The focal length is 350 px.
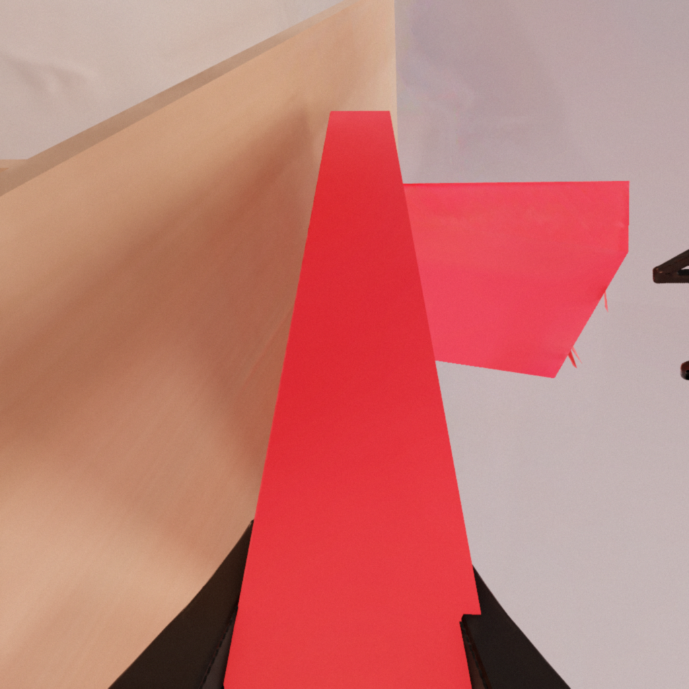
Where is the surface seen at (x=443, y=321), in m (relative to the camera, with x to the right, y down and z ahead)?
(0.172, -0.041, 0.606)

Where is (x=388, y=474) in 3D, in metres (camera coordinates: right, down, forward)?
(0.009, 0.028, 0.075)

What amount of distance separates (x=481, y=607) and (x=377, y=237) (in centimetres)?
11.7

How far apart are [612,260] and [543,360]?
21.9 cm

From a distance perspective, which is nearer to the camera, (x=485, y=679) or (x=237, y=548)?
(x=485, y=679)

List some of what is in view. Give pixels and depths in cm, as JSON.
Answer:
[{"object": "red paper bag", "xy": [480, 243], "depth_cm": 46.8}]

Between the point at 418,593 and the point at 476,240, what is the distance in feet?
1.562

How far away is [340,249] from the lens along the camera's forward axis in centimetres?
13.1

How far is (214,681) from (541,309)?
56.6 centimetres

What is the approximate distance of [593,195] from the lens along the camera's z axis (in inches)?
18.01

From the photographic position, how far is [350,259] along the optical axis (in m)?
0.127

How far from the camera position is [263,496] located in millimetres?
72

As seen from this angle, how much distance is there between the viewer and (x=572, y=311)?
498 millimetres

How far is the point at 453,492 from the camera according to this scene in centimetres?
7.2

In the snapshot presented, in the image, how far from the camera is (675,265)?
0.266 metres

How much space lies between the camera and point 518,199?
18.79 inches

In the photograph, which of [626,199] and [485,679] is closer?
[485,679]

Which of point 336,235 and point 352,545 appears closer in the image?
point 352,545
